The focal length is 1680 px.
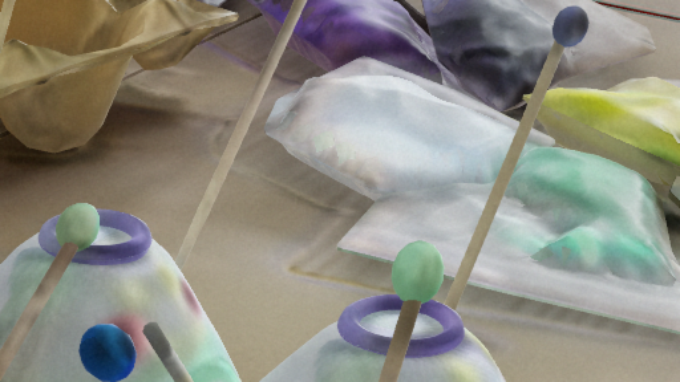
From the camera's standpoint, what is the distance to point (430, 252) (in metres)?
0.174

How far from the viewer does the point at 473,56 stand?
413 millimetres

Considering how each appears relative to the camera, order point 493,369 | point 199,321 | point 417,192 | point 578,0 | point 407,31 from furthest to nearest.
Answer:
point 578,0 > point 407,31 > point 417,192 > point 199,321 > point 493,369

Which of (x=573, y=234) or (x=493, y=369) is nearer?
(x=493, y=369)

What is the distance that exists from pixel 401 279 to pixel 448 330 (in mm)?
40

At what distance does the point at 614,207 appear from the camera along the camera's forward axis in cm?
34.1

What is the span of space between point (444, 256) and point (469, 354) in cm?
10.7

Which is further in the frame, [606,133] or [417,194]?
[606,133]

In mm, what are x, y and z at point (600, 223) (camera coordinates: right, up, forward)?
(52, -6, 334)

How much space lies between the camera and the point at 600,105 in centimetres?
38.2

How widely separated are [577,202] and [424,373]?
14.3 cm

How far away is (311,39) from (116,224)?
193mm

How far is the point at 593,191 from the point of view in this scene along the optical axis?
346 millimetres

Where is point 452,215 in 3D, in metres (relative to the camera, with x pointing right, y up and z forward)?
(0.023, -0.005, 0.337)

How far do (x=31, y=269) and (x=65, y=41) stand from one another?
16.2cm

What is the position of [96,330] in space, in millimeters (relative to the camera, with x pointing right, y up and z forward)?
(-23, -13, 157)

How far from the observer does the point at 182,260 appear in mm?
256

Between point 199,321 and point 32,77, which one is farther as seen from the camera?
point 32,77

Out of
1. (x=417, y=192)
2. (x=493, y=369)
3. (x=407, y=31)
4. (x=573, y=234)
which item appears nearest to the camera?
(x=493, y=369)

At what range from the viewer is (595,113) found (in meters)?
0.380

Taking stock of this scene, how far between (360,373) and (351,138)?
0.500 ft

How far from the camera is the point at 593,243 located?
0.325 meters

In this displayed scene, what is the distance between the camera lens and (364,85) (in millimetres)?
376
